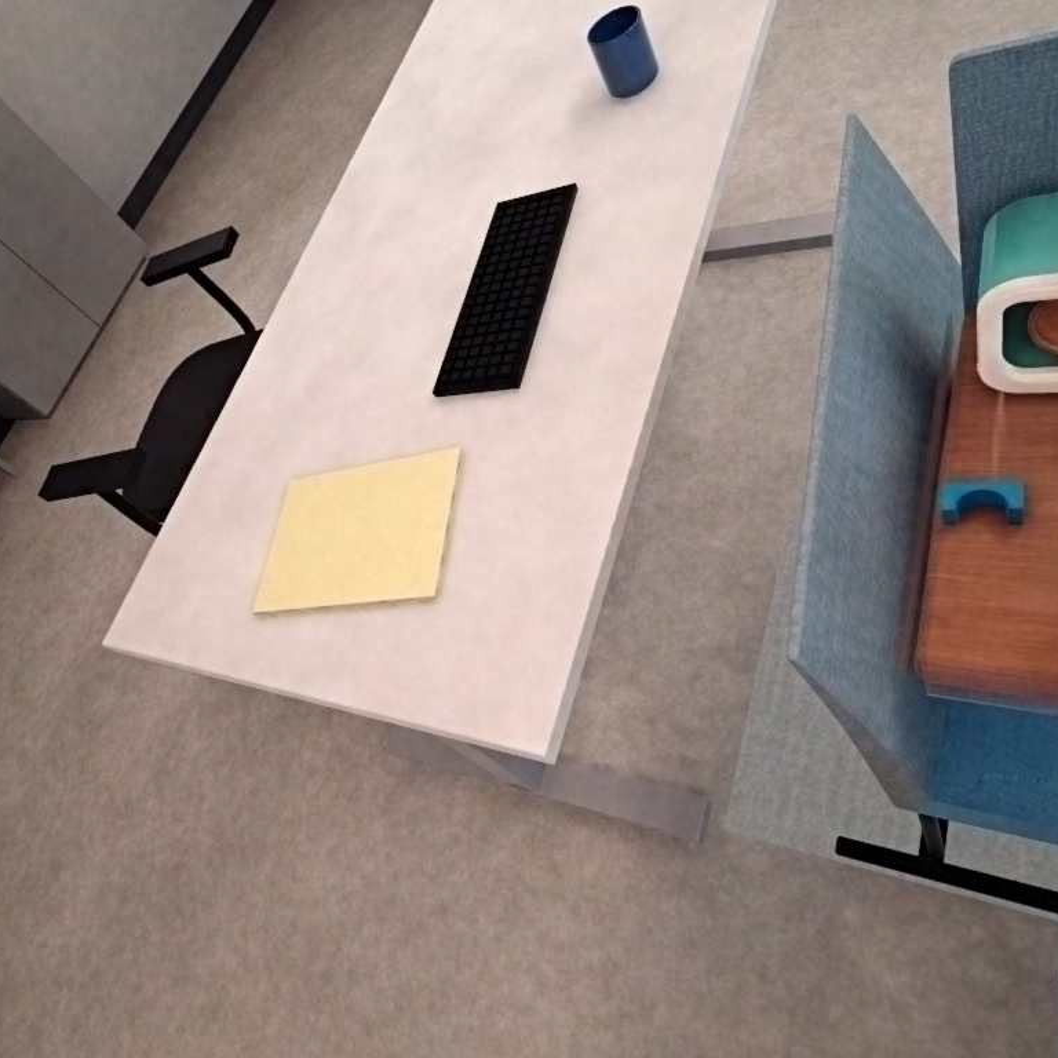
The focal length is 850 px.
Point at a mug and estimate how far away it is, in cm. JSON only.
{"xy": [627, 79], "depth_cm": 124.1}
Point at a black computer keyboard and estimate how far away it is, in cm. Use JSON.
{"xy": [520, 294], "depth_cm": 114.2}
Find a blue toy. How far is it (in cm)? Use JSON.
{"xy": [1006, 492], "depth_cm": 73.6}
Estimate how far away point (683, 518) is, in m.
1.696
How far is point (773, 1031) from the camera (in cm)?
120.6
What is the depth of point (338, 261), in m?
1.470
